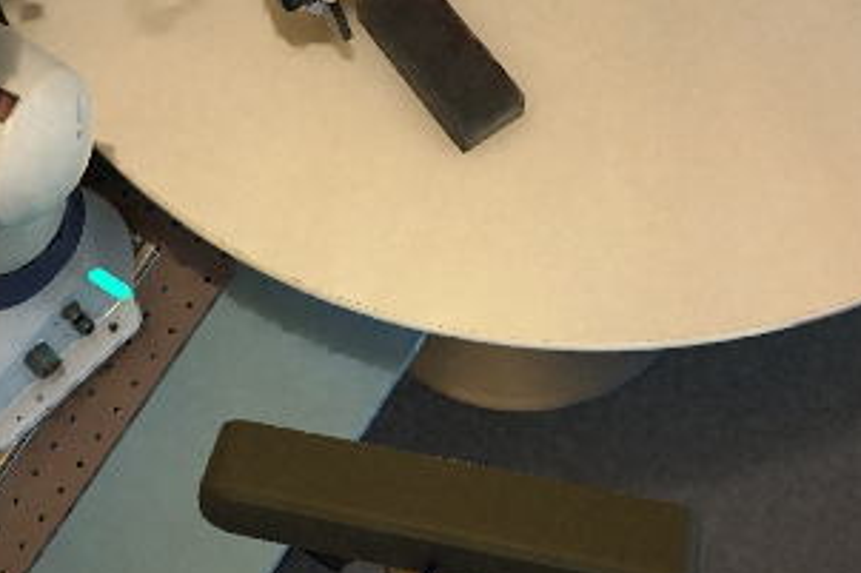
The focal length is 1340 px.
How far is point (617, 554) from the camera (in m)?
0.443
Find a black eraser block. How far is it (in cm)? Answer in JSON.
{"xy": [457, 52], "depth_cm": 87.1}
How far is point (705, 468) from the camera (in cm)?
188.0
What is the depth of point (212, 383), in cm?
107.5
